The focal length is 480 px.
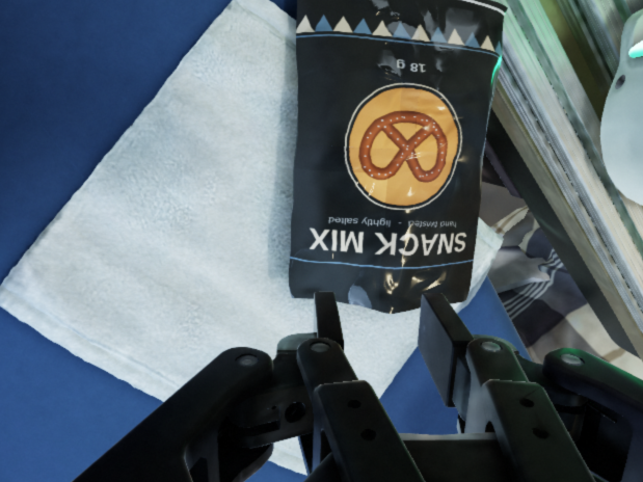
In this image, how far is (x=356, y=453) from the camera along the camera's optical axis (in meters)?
0.08

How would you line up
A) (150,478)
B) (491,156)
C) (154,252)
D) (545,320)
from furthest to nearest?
(545,320)
(491,156)
(154,252)
(150,478)

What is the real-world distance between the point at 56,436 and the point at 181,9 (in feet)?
0.84

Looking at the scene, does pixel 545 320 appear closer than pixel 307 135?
No

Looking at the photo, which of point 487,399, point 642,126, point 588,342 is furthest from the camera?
point 588,342

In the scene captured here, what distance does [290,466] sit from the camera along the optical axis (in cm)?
33.1

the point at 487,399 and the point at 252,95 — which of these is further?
the point at 252,95

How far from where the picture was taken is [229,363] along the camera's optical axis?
0.378 ft

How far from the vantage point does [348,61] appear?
25.2cm

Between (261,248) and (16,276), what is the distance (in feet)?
0.43

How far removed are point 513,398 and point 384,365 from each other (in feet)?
0.79

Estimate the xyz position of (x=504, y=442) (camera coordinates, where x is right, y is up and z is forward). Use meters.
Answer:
(0.034, -0.037, 0.089)

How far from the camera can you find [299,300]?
303 mm

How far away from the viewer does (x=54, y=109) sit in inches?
9.65

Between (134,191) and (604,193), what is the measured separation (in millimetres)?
371

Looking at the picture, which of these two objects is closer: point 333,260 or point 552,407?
point 552,407

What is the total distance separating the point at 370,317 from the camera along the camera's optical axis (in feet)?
1.05

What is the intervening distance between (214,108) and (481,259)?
20.3 cm

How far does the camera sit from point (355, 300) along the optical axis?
27.9 cm

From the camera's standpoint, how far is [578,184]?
0.41m

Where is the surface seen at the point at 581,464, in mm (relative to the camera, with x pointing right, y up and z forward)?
(43, -37, 80)

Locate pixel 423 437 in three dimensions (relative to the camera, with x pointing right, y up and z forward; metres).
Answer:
(0.020, -0.039, 0.096)

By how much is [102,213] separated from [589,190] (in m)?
0.37
